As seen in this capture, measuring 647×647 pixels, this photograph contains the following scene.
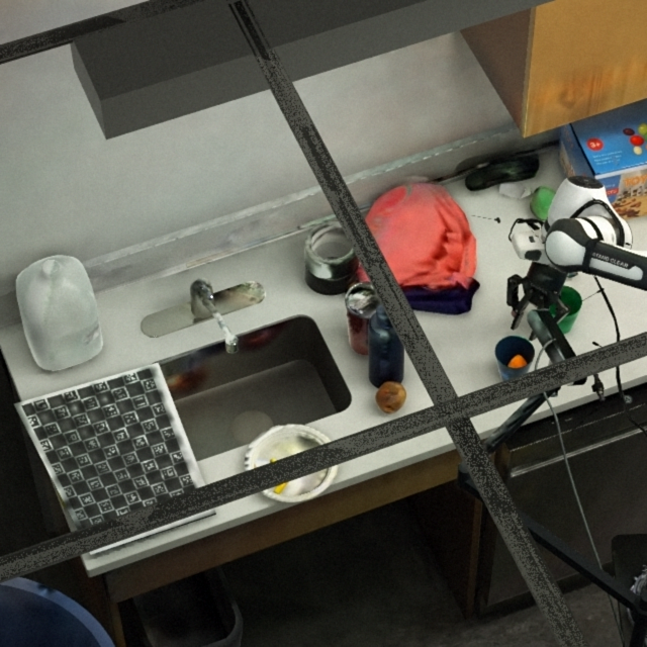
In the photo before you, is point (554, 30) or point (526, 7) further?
point (554, 30)

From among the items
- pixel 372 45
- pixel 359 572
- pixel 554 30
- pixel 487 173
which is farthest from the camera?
pixel 359 572

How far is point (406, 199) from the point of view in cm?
452.6

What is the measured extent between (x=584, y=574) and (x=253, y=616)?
138.7 cm

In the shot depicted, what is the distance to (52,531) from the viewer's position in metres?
5.150

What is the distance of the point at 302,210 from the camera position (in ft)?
14.823

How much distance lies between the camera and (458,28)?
95.74 inches

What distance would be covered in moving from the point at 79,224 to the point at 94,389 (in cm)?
33.1

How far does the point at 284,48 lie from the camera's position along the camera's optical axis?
7.691 feet

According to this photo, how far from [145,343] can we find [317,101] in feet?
1.995

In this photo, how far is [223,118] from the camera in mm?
4221

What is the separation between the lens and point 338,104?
4.322 m

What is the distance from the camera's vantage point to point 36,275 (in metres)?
4.214

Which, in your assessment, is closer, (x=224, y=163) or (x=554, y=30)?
(x=554, y=30)

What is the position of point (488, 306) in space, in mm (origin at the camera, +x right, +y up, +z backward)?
(341, 34, -4437)

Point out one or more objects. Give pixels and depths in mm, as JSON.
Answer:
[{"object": "purple cloth", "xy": [420, 300], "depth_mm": 4424}, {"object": "water jug", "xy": [52, 329], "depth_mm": 4234}]

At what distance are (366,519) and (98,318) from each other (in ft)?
3.690

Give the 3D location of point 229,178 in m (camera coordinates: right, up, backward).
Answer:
(-0.190, 0.295, -4.372)
